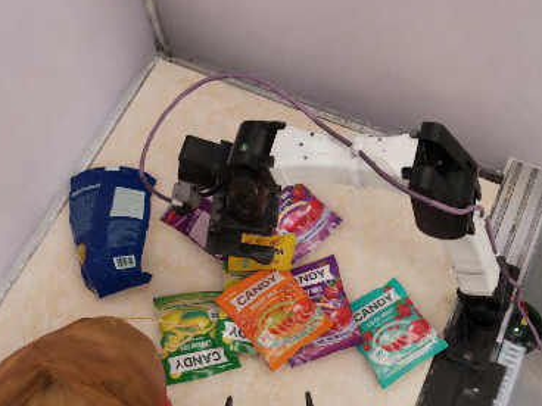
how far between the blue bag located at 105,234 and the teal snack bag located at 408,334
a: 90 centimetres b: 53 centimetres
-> b
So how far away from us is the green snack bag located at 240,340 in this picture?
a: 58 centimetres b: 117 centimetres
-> b
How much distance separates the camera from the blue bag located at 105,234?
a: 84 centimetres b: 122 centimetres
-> b
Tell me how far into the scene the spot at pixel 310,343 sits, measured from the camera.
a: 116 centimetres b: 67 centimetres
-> a
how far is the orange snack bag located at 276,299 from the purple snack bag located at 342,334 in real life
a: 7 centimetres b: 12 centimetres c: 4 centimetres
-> b
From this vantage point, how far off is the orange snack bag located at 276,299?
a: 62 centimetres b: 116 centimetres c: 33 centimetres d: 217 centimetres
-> b
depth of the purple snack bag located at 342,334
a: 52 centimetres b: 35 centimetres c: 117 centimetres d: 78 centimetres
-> c
